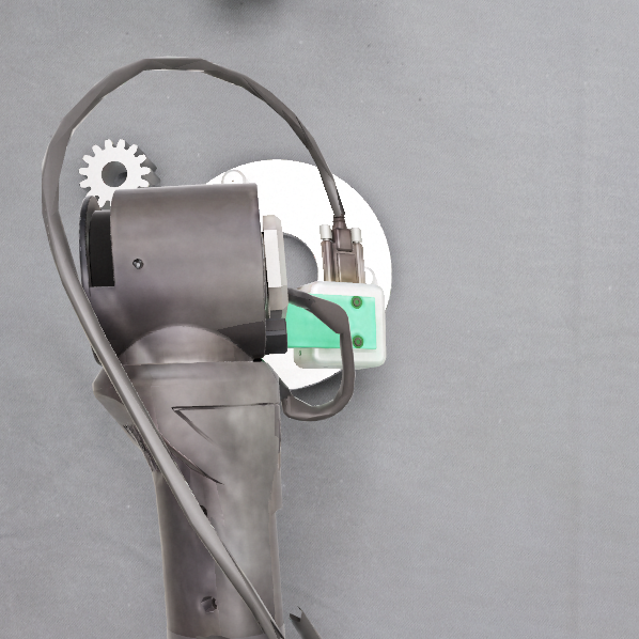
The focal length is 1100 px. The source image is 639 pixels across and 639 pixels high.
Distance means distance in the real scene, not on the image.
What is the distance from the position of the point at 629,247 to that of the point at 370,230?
15.4 centimetres

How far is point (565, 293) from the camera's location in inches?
25.36

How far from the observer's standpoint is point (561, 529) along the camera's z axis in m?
0.63

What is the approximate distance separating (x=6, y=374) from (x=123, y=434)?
7.9cm

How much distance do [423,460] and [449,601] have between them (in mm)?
83

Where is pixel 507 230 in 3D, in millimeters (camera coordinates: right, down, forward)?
(112, -53, 652)

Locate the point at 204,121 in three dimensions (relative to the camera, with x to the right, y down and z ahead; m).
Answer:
(-0.069, -0.119, 0.677)

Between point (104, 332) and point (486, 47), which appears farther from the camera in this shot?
point (486, 47)

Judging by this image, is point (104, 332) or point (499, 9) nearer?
point (104, 332)

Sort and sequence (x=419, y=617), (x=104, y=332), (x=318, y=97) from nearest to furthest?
(x=104, y=332), (x=419, y=617), (x=318, y=97)

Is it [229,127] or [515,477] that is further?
[229,127]

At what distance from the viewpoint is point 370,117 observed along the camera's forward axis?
668mm

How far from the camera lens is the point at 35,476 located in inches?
26.07

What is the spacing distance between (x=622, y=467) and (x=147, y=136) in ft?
1.14

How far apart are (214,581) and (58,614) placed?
1.059ft

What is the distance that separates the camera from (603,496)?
628 millimetres

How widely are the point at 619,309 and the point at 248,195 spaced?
326mm

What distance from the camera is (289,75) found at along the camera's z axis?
2.217 feet

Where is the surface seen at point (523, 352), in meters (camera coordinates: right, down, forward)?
(0.120, 0.019, 0.643)

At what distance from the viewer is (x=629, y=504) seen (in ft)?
2.05

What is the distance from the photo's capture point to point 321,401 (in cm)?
65.1

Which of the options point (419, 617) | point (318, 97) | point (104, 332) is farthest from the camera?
point (318, 97)

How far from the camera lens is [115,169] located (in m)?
0.67
